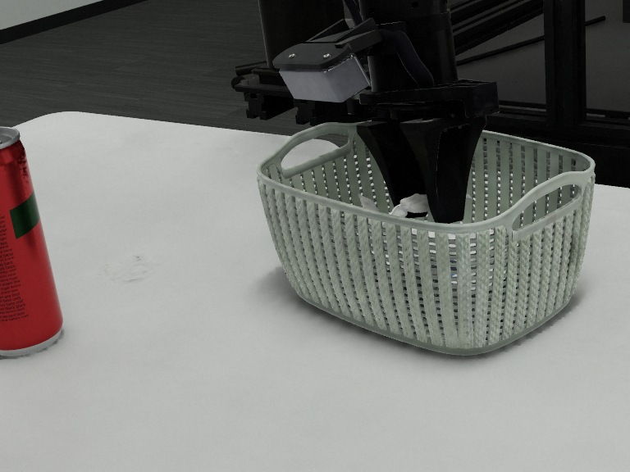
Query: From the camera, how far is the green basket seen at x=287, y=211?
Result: approx. 719 millimeters
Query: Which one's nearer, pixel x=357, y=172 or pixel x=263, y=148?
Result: pixel x=357, y=172
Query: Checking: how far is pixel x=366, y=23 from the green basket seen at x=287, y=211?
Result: approx. 132 millimeters
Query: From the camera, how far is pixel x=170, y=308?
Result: approx. 784 millimeters
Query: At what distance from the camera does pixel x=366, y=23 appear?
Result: approx. 679 millimeters
